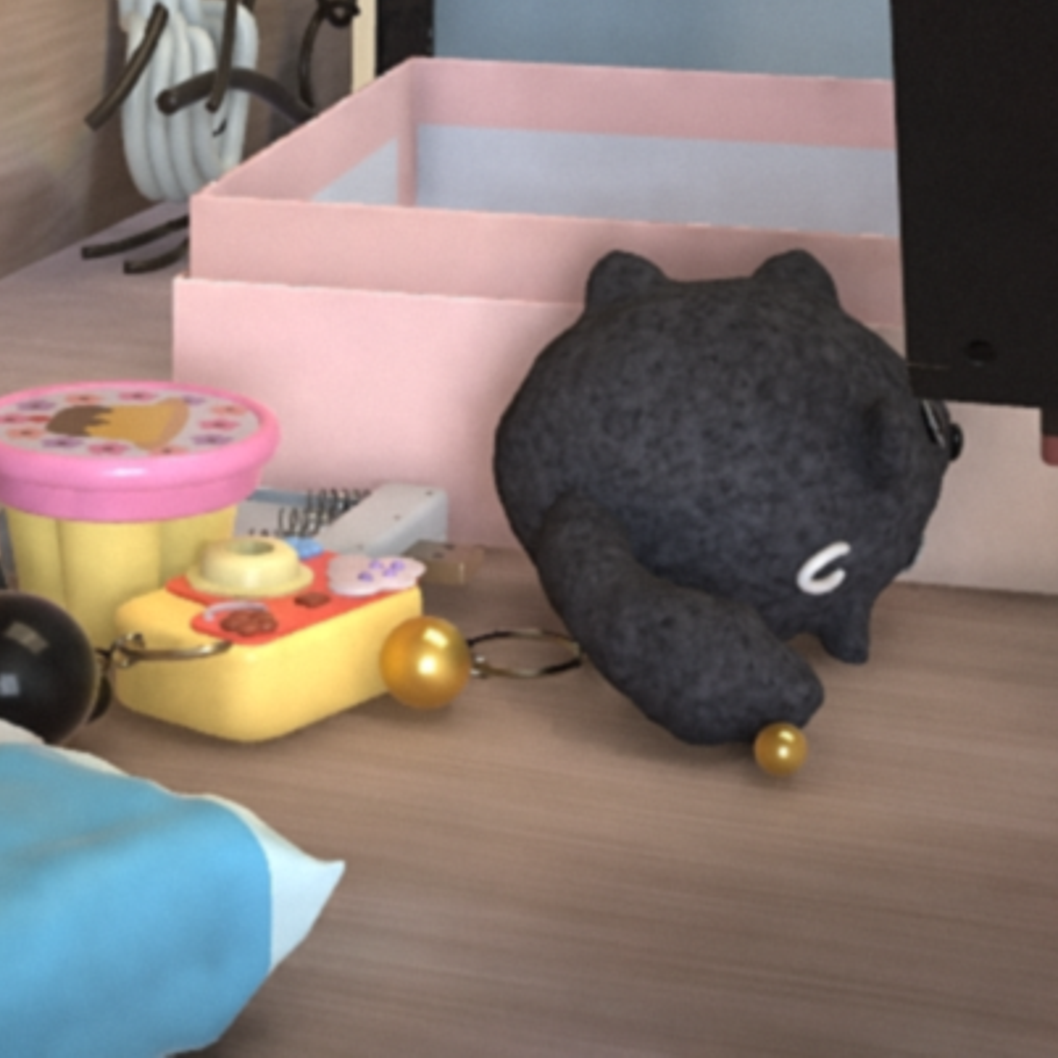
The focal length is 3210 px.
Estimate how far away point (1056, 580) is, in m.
0.613
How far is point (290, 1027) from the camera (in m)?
0.431
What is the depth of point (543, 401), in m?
0.570
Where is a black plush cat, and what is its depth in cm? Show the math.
Location: (701, 548)
Endpoints: (532, 366), (889, 585)
Span in the image = sqrt((889 - 532)^2 + (585 - 366)^2) = 419 px
Actual span ≈ 7.5 cm
Depth = focal length * actual span / span in the image = 3210 * 7.5 / 419 = 57.5 cm
